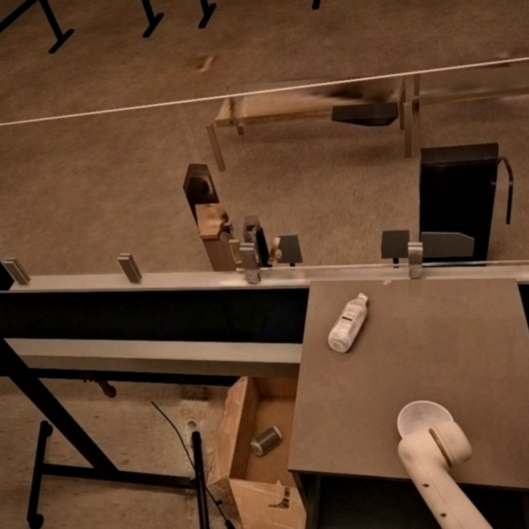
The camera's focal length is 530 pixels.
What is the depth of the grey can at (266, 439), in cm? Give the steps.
Actual span: about 12.6 cm
Endpoints: (253, 449), (279, 431)
Span in the image = sqrt((279 - 253)^2 + (449 - 431)^2) = 32 px
Distance = focal length * actual span / span in the image = 530 * 12.6 / 32 = 208.7 cm
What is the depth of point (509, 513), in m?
1.367
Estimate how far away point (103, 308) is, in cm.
217.4
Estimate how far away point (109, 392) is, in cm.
262.3
